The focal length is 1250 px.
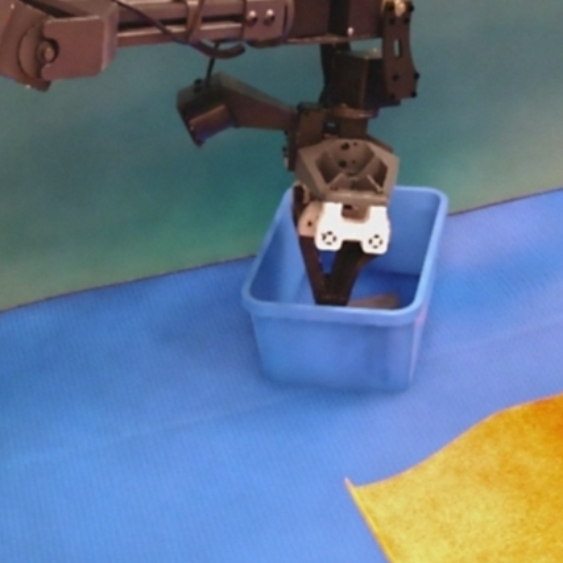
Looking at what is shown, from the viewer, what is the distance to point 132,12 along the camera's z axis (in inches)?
25.62

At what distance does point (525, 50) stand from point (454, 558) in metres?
0.470

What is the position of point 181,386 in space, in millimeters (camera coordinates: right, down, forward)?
(-73, 77, 906)

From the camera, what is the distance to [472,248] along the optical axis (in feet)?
3.383

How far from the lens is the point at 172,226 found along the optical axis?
40.03 inches

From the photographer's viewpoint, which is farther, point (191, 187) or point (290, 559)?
point (191, 187)

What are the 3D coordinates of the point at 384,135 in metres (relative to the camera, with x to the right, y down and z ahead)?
(0.085, -0.121, 1.040)

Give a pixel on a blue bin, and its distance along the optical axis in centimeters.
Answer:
[286,348], 88.3 centimeters

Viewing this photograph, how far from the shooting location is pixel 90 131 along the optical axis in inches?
37.97

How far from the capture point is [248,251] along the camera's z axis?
1.032 metres

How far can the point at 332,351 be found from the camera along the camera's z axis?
87.4 centimetres

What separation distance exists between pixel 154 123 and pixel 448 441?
0.340 m

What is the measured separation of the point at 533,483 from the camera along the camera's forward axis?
80.4cm

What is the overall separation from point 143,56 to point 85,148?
8.4cm

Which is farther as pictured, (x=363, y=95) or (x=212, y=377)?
(x=212, y=377)

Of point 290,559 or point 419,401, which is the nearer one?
point 290,559

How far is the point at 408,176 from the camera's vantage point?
1057mm

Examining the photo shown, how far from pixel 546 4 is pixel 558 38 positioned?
32 millimetres
